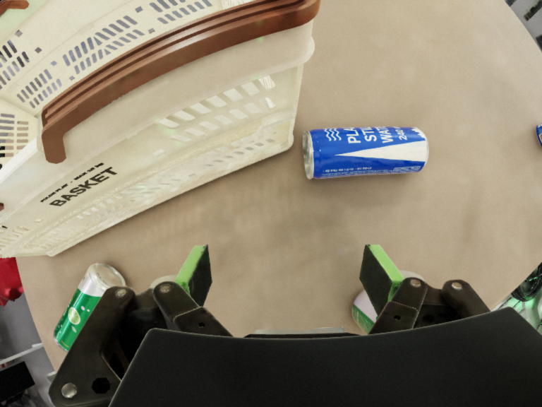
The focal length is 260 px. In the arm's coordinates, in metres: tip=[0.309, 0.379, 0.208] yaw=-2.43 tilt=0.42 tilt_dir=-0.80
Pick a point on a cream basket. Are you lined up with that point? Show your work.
Cream basket: pixel (152, 140)
Where the gripper would land: (282, 243)
Error right in the picture ~ -0.088 m
Error up in the picture ~ 0.071 m
Picture right, in the arm's axes = (cos(yaw), sin(yaw)) = (cos(-2.43), sin(-2.43)) = (-0.757, -0.653)
Picture up, in the arm's axes = (-sin(yaw), cos(yaw)) = (0.653, -0.757)
Move = error right * picture right + error up * picture up = -0.088 * (-0.757, -0.653) + 0.071 * (0.653, -0.757) = (0.113, 0.004) m
Goal = tip + move = (0.309, 0.379) + (0.113, 0.004) = (0.422, 0.383) m
Length of the move = sqrt(0.113**2 + 0.004**2) = 0.113 m
Lined up (within 0.02 m)? 0.113 >= 0.02, so no
